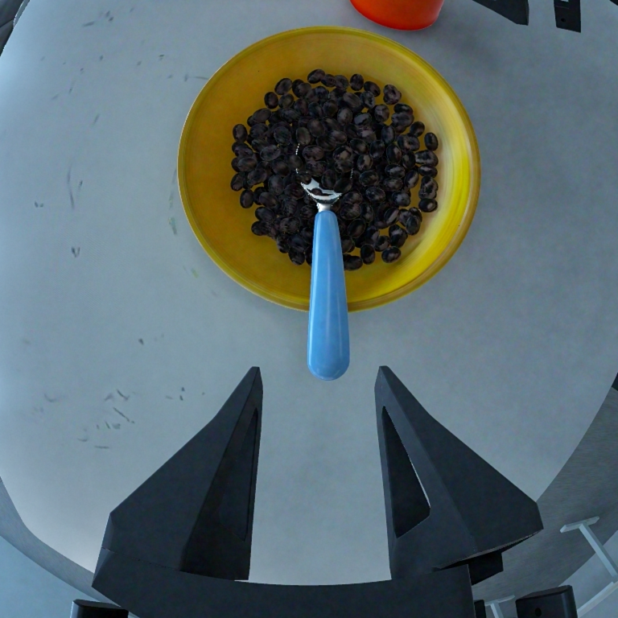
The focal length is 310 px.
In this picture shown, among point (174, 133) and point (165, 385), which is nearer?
point (174, 133)

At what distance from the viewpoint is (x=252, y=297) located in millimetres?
198

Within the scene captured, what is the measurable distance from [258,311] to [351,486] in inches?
6.90

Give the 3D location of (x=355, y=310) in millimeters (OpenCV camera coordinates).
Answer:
(22, 1, 146)

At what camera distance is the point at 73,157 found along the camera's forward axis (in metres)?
0.171

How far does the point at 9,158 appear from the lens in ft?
0.546

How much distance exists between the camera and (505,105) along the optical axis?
158 millimetres

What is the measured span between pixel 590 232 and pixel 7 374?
0.603 metres

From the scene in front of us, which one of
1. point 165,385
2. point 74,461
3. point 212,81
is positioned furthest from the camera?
point 74,461

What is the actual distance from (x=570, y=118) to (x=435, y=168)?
0.560ft

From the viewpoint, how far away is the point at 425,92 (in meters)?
0.127

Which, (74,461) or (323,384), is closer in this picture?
(323,384)

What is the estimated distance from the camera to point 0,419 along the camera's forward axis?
0.245 metres

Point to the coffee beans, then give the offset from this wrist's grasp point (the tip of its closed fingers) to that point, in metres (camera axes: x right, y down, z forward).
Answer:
[386, 213], offset (0.037, -0.077, 0.040)

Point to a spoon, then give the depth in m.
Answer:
[329, 334], 0.136 m

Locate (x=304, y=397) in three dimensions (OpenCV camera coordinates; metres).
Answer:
(-0.003, 0.064, 0.216)

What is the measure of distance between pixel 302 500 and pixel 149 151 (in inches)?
12.30

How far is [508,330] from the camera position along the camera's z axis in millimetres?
201

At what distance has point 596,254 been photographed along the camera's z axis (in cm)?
18.3
